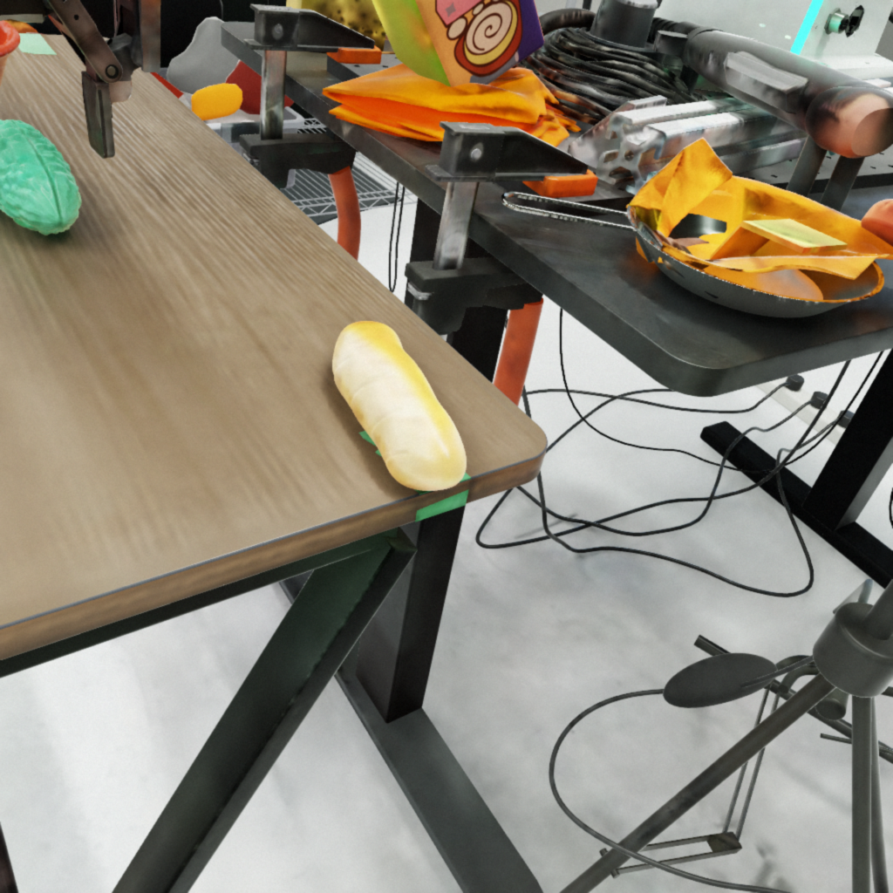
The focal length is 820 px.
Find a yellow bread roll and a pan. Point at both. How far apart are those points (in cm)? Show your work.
Yellow bread roll: at (398, 427), depth ≈ 29.8 cm
Pan: at (734, 285), depth ≈ 38.8 cm
Offset across the image ≈ 16.9 cm
Depth offset = 38.8 − 29.8 = 9.0 cm
Total distance = √(offset across the image² + depth offset²) = √(16.9² + 9.0²) = 19.1 cm
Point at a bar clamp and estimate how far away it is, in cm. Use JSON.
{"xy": [457, 279], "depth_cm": 47.6}
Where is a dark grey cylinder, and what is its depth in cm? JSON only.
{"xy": [866, 112], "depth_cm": 45.4}
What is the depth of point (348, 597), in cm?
32.8
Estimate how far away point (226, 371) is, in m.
0.346
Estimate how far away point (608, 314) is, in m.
0.394
